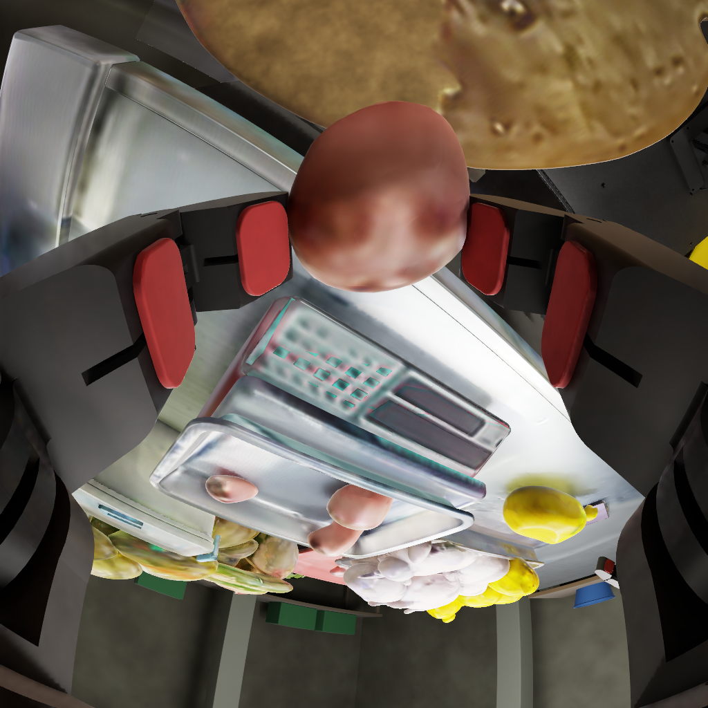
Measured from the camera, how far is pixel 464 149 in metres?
0.302

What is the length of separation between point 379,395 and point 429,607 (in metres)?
0.792

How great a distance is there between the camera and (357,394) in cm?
36.5

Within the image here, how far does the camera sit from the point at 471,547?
30.16 inches

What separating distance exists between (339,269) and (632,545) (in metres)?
0.134

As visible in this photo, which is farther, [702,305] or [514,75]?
[514,75]

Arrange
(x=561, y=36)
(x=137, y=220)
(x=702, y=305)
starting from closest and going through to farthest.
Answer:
(x=702, y=305) < (x=137, y=220) < (x=561, y=36)

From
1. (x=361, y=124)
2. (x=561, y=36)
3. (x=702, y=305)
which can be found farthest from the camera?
(x=561, y=36)

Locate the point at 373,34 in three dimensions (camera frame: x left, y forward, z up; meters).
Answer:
(-0.017, 0.231, 0.281)

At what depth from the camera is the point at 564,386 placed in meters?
0.076

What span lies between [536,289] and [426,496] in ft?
1.126

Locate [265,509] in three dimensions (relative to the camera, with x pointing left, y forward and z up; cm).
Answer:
(13.0, 48.8, -22.8)

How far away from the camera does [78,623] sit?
0.108 feet

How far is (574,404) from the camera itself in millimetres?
70

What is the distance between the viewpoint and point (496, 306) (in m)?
0.884

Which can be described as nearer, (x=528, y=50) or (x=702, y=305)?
(x=702, y=305)

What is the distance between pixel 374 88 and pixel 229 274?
0.268 metres

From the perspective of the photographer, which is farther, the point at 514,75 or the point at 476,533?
the point at 476,533

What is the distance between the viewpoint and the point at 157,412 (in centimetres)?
7.2

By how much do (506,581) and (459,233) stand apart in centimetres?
100.4

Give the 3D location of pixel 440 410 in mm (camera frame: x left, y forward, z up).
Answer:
(-97, 397, -64)

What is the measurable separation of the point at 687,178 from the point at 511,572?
1102 mm

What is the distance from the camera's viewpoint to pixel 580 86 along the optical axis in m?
0.231
